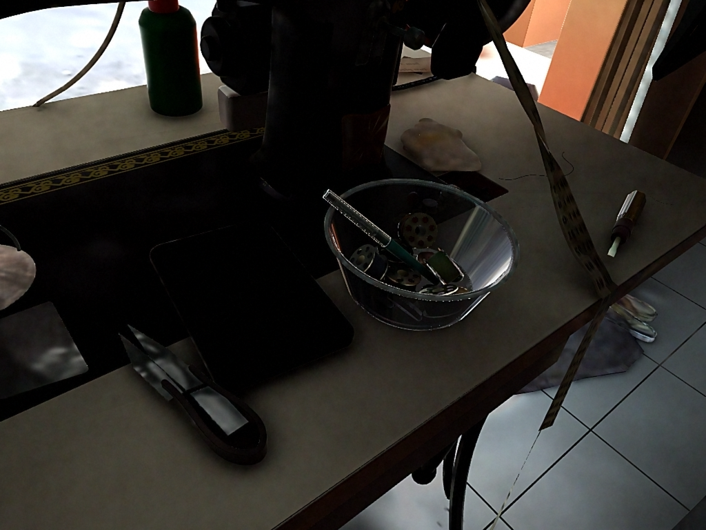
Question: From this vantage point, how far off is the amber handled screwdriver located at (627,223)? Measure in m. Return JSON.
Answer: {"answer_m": 0.354}

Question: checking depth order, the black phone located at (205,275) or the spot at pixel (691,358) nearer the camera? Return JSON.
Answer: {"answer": "black phone located at (205,275)"}

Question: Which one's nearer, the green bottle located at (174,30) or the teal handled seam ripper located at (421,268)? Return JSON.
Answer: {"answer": "teal handled seam ripper"}

